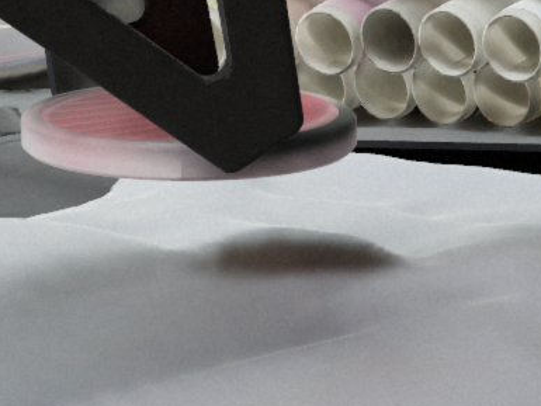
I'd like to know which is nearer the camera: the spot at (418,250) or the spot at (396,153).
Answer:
The spot at (418,250).
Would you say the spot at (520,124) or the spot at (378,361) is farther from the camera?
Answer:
The spot at (520,124).
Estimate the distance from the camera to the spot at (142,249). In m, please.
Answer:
0.560m.
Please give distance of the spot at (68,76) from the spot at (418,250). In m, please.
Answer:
0.262m.
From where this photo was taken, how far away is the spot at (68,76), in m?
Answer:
0.799m.
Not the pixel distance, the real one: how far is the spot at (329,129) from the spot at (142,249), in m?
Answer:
0.068m.
